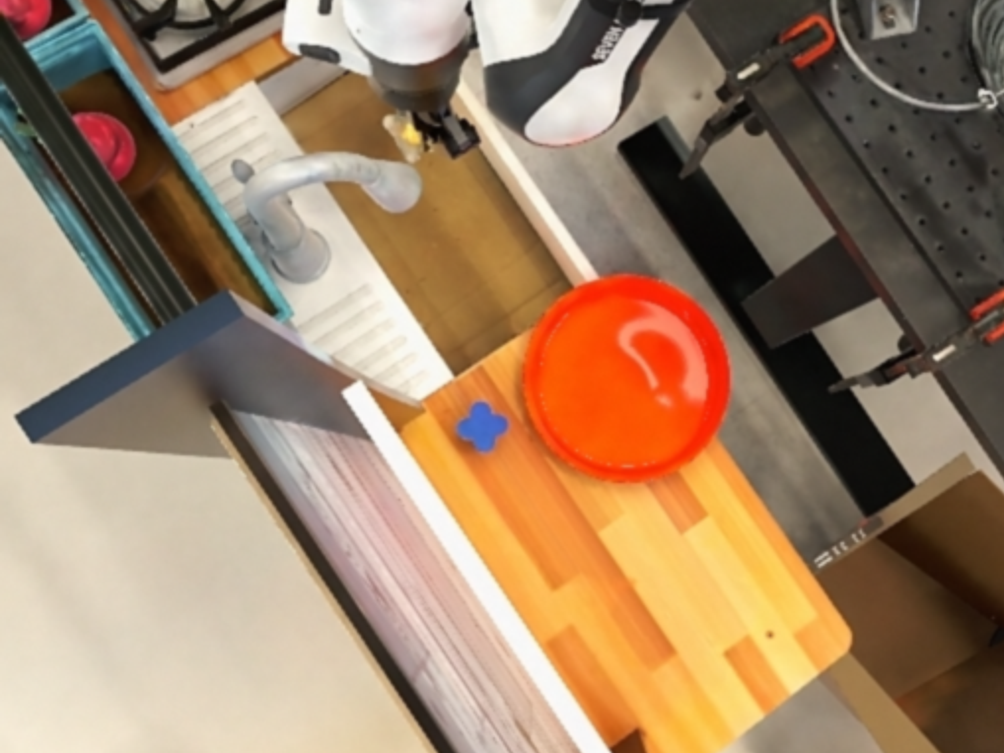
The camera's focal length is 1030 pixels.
The blue block @ x=488, y=428 and the grey faucet @ x=338, y=166 differ in depth, and the closer of them is the grey faucet.
The straight-line distance between the blue block @ x=488, y=428 and the grey faucet @ x=338, y=166 is 10.3 inches.
For the red plate @ x=626, y=345, the width is 7.2 inches.
Measured from the camera, the red plate @ x=626, y=345 is 36.4 inches away.
